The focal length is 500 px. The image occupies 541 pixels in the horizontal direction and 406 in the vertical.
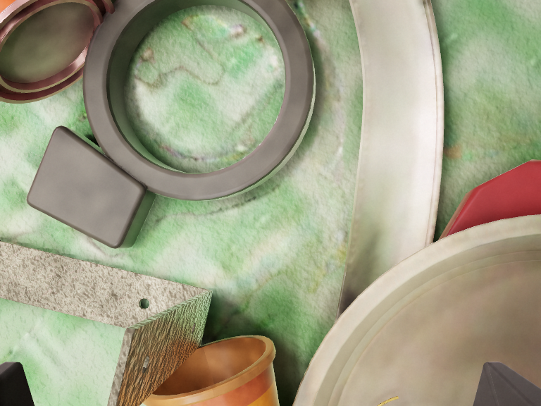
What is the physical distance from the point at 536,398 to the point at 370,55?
0.597 feet

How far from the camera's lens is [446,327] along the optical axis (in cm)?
21.5

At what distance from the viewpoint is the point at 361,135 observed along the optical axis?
23.5 cm

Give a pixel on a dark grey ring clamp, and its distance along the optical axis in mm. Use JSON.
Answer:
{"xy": [97, 203], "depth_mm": 232}

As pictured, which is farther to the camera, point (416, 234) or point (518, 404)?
point (416, 234)

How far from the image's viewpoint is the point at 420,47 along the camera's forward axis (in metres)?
0.232

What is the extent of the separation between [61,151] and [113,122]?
0.028m

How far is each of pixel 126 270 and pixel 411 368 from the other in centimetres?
14.0

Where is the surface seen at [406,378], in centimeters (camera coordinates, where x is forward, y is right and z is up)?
(21.6, 5.9, -7.5)

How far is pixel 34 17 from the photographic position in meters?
0.208

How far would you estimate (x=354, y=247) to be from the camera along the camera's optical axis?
235 mm

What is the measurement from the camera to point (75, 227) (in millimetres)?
232

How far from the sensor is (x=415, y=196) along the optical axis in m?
0.235

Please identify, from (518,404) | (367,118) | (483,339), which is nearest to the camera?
(518,404)

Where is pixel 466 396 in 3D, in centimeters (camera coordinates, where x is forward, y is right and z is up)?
(21.4, 8.4, -8.3)

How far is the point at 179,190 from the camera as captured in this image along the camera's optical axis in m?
0.232

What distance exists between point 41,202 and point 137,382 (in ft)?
0.415

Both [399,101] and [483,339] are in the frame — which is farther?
[399,101]
